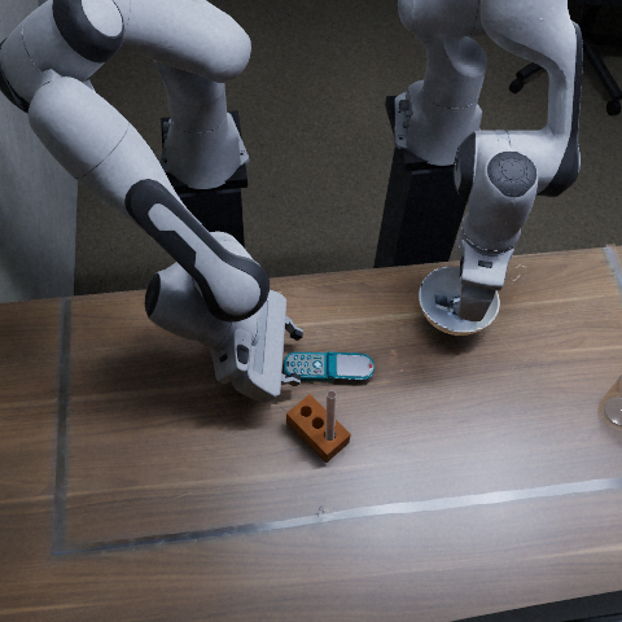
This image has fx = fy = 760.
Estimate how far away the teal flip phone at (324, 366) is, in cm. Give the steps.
Actual size ~ 15.8 cm
Edges: (283, 366), (374, 366)
Size in pixels = 374 - 283 = 91 px
Depth = focal length * actual size / size in pixels = 760 * 15.8 / 91 = 132.0 cm
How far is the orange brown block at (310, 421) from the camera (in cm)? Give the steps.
Actual size ~ 10.4 cm
Edges: (294, 405), (340, 450)
Size in pixels = sqrt((340 - 294)**2 + (450 - 405)**2) = 64 px
Depth = focal length * actual size / size in pixels = 760 * 10.4 / 64 = 123.5 cm
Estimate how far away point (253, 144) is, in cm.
284.7
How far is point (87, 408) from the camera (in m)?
1.318
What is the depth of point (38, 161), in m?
2.224
